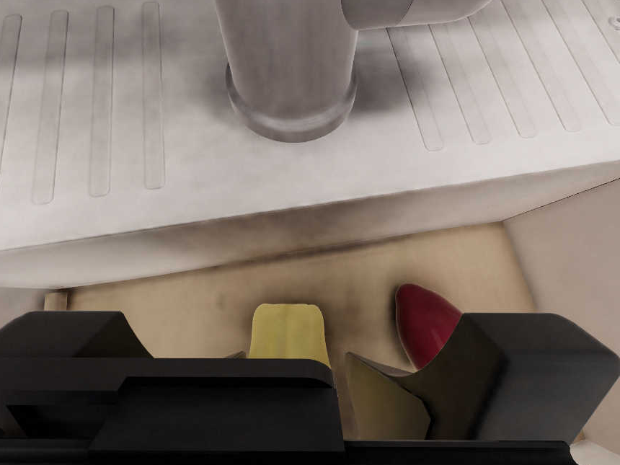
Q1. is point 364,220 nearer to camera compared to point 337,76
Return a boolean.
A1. false

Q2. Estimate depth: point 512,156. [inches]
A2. about 3.9 inches

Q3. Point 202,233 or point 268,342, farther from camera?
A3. point 268,342

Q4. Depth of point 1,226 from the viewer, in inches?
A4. about 3.1 inches

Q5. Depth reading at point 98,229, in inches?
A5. about 3.2 inches

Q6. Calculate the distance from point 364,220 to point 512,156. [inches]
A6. about 2.4 inches

